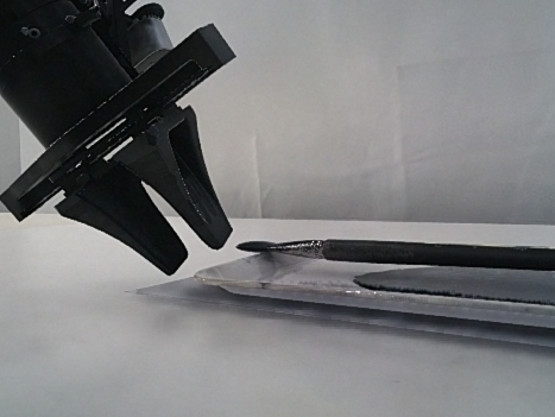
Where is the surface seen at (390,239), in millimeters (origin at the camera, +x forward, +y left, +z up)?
(559, -116, -32)

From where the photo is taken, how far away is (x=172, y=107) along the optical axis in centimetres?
26.6

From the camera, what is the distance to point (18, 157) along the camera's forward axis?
1.408 meters

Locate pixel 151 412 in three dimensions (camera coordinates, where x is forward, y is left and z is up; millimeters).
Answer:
(139, 33, -53)

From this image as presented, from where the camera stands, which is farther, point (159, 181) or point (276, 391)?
point (159, 181)

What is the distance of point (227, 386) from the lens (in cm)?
15.6

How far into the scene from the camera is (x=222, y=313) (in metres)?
0.247

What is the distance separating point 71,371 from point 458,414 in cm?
11.7

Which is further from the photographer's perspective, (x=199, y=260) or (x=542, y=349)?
(x=199, y=260)

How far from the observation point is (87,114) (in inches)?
9.78

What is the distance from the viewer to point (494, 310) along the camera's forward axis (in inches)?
8.02

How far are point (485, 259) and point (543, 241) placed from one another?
276 mm

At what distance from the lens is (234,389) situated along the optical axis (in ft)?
0.507

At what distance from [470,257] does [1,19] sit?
252 millimetres

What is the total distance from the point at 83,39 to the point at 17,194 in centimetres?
10.0

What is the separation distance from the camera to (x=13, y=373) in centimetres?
16.9
